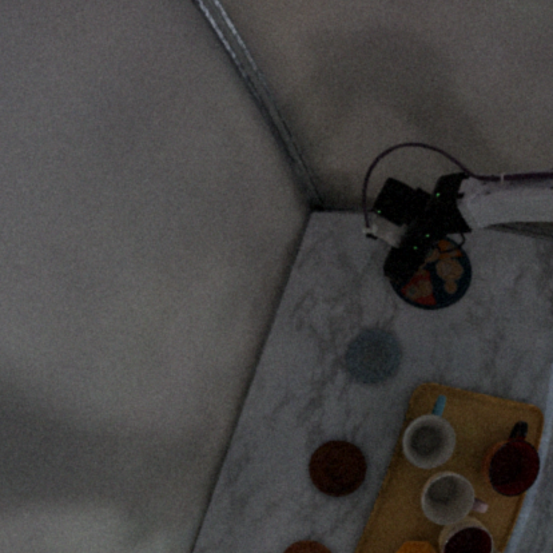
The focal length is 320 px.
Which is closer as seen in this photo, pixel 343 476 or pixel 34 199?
pixel 34 199

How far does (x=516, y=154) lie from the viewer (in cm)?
47.5

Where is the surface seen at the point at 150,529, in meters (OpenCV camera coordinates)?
(-0.239, 0.459, 0.420)

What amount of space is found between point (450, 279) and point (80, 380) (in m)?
0.668

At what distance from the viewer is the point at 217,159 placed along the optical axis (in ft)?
1.690

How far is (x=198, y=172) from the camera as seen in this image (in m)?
0.482

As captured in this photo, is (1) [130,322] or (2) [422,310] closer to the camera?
(1) [130,322]

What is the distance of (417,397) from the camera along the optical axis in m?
0.508

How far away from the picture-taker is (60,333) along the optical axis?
30.7 cm

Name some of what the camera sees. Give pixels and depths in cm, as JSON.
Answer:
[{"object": "pale pink cup", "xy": [449, 492], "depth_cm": 39.6}, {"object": "red cup", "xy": [517, 472], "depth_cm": 35.8}]

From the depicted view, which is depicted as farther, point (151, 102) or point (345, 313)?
point (345, 313)

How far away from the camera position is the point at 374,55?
0.436 meters

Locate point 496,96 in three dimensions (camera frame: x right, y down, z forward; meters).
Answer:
(0.372, -0.322, 0.397)

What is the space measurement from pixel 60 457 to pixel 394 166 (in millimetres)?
812

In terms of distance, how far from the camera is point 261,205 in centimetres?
65.0

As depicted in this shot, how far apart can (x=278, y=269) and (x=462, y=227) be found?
442 millimetres

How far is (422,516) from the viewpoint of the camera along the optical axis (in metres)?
0.397

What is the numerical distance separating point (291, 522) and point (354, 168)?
30.85 inches
